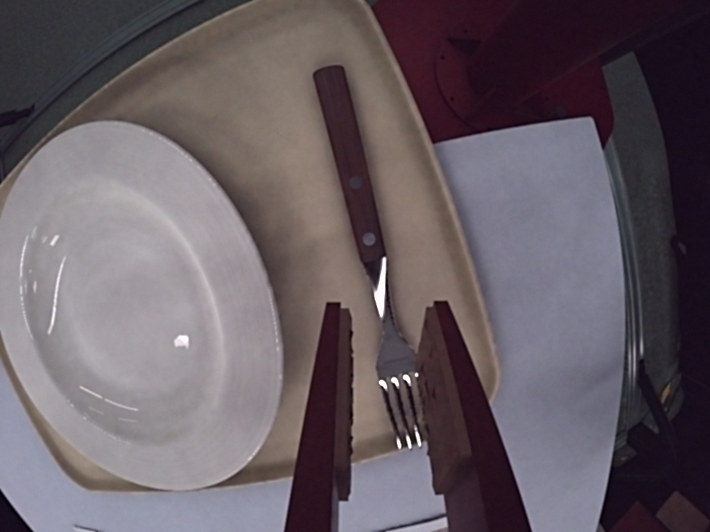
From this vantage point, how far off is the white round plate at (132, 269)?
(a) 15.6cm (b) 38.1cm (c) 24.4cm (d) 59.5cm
a
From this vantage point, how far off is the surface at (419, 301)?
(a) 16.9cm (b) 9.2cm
a
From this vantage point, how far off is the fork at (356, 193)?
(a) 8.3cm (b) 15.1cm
b
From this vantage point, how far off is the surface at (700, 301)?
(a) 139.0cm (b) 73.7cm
b
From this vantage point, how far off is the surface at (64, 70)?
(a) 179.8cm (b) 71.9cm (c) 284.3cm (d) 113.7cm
b
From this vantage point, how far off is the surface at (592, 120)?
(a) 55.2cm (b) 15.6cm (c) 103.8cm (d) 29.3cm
b
